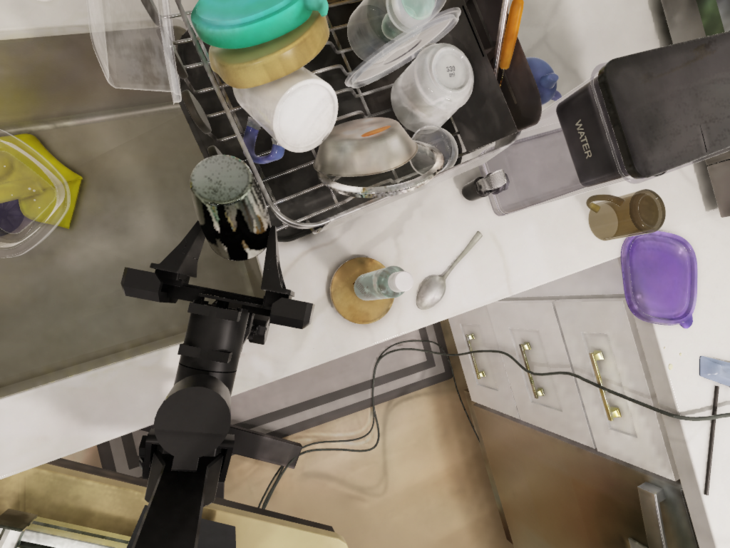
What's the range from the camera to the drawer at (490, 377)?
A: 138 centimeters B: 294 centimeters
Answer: A
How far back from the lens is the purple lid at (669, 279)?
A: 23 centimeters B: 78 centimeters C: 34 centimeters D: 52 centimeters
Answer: B
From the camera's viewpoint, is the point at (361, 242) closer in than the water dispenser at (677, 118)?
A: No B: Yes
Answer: A
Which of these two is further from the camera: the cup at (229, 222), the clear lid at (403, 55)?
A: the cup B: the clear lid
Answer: B
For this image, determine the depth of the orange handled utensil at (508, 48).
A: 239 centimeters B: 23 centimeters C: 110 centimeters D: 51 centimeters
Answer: D
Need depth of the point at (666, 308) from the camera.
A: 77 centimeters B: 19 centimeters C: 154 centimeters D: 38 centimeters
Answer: A
